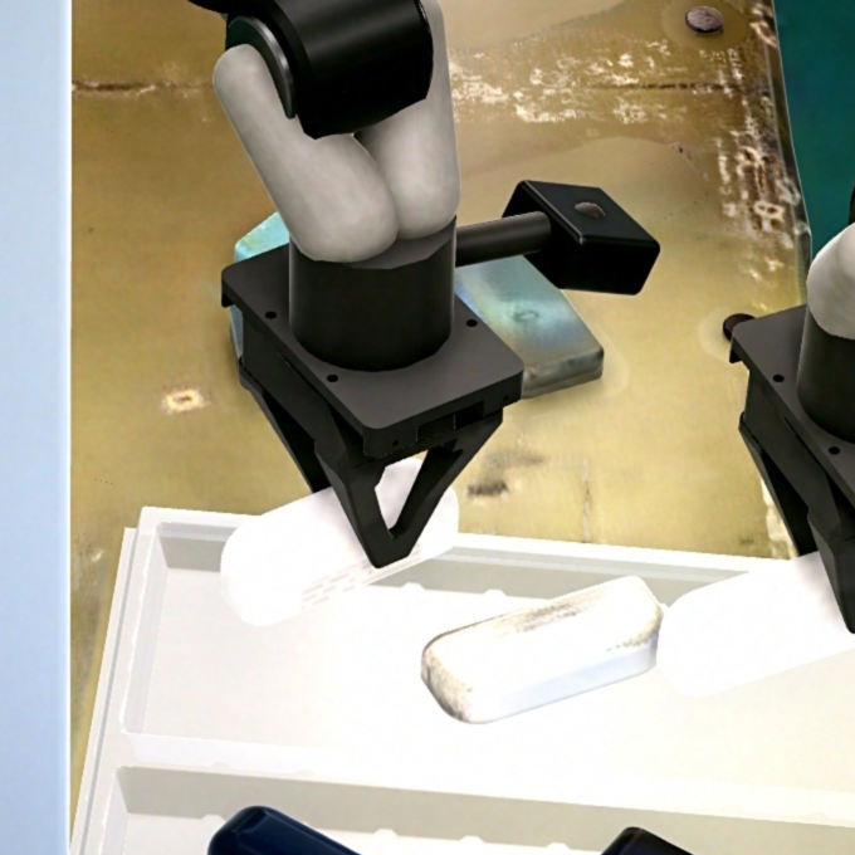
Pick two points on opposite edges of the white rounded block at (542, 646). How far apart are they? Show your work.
Actual span ≈ 3.6 cm
Endpoints: (530, 606), (560, 701)
Span in pixels = √((560 - 530)² + (701 - 606)²) = 100 px
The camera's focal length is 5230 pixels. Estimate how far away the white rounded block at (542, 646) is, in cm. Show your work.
Depth = focal length × actual span / span in pixels = 5230 × 3.6 / 100 = 188.3 cm
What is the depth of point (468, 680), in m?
1.870
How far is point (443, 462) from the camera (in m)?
1.842
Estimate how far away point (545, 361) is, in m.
2.022
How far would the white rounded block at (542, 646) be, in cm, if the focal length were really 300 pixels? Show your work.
Depth = focal length × actual span / span in pixels = 300 × 3.6 / 100 = 10.8 cm
